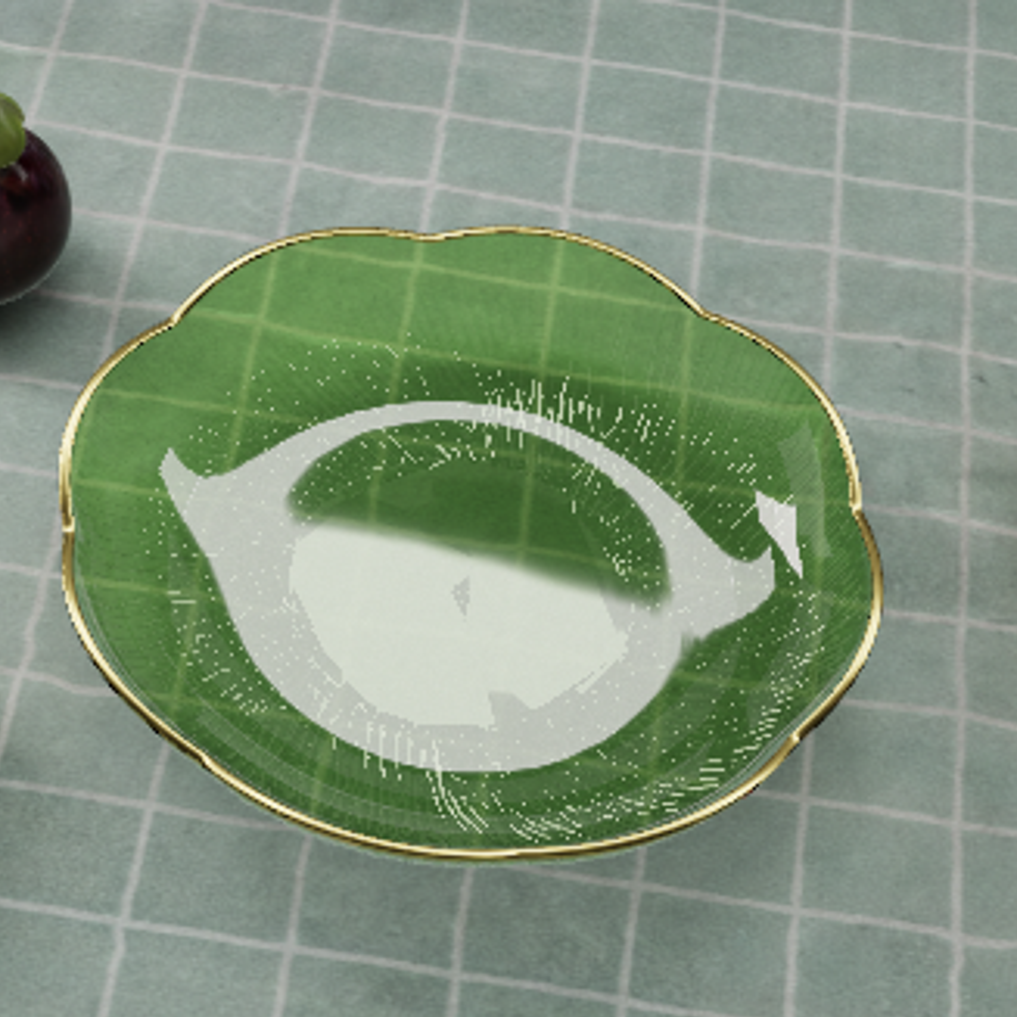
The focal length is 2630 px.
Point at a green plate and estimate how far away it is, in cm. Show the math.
Position in the image: (660, 511)
Edges: (62, 553), (873, 538)
Size in the image = sqrt((873 - 62)^2 + (553 - 538)^2) = 811 px
True size: about 24.6 cm
Distance = focal length * true size / size in the image = 2630 * 24.6 / 811 = 79.8 cm
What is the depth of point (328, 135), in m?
0.93
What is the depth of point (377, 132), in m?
0.94
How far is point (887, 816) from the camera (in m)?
0.79
